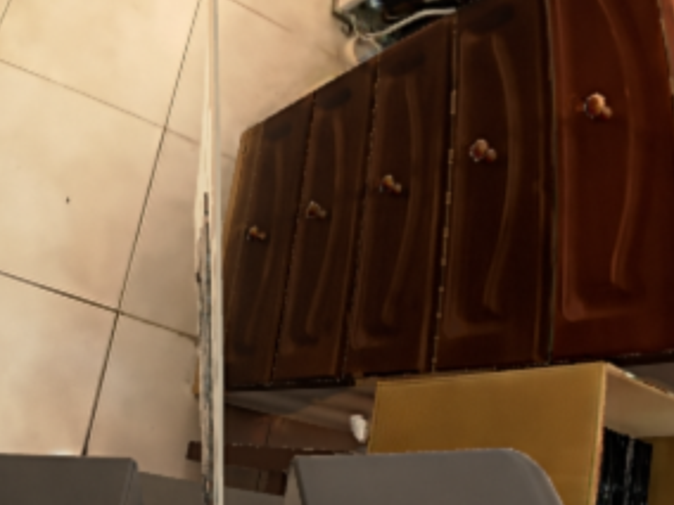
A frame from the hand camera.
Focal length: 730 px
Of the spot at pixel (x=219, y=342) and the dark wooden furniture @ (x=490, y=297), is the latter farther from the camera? yes
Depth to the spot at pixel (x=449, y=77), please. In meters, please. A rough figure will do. 0.89 meters
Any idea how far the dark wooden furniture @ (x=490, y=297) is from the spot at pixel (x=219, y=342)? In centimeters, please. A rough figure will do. 63 centimeters
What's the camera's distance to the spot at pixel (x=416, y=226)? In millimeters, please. 856 millimeters
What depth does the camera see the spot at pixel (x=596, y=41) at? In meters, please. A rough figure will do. 0.71 meters
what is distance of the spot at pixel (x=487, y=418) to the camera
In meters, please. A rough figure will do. 0.66 meters
